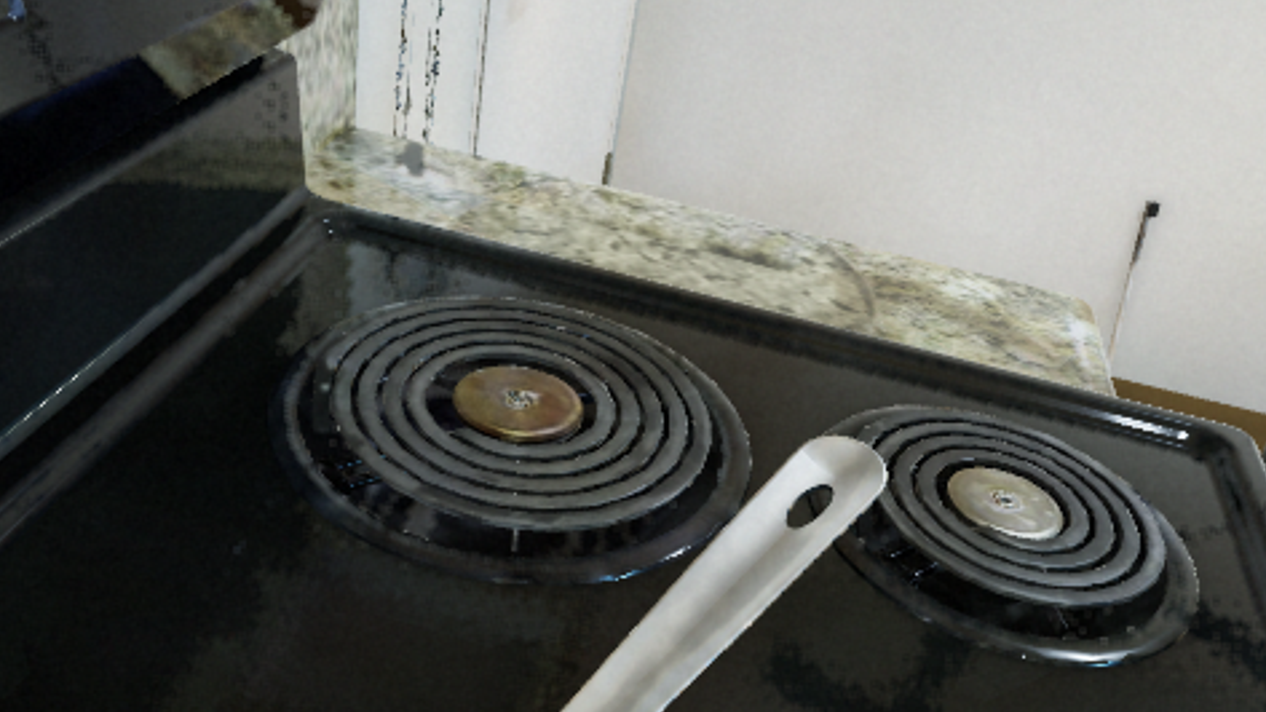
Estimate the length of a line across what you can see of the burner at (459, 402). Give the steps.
True size ~ 18.8 cm
Edge pixels: (323, 351), (684, 487)
Apparent size = sqrt((684 - 323)**2 + (487 - 351)**2) = 386 px
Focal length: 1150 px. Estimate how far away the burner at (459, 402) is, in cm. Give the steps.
Distance from the camera = focal length * true size / apparent size = 1150 * 18.8 / 386 = 56.0 cm
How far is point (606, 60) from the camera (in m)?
2.080
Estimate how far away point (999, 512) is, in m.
0.536
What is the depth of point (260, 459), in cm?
50.9
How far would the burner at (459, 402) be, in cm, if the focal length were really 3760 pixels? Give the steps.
Distance from the camera = focal length * true size / apparent size = 3760 * 18.8 / 386 = 183.1 cm
